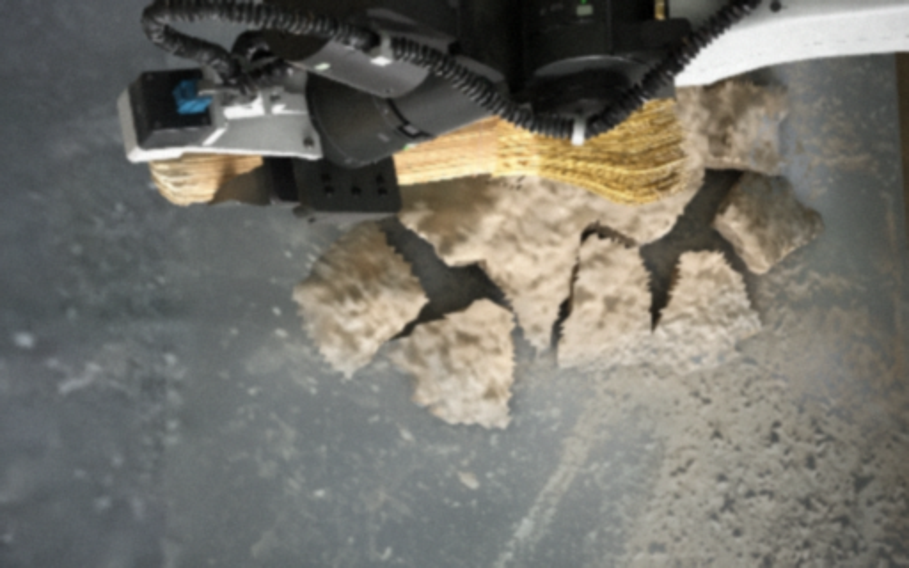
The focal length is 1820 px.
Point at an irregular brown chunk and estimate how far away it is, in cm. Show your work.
Pixel: (782, 228)
Edge pixels: (734, 184), (791, 250)
Apparent size = √((791 − 734)² + (250 − 184)²) = 87 px
Physical size ≈ 5.1 cm
Depth = focal length × physical size ÷ apparent size = 1820 × 5.1 ÷ 87 = 106.7 cm
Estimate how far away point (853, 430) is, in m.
1.076
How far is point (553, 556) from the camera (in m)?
1.046
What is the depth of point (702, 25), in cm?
75.3
